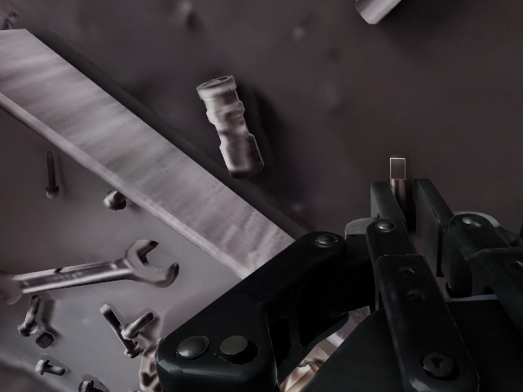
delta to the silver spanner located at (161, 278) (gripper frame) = left 123 mm, down 77 mm, forward 63 mm
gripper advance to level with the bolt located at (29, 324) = 82 mm
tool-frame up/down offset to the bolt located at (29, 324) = down 126 mm
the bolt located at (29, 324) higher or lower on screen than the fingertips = lower
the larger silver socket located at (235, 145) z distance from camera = 199 mm
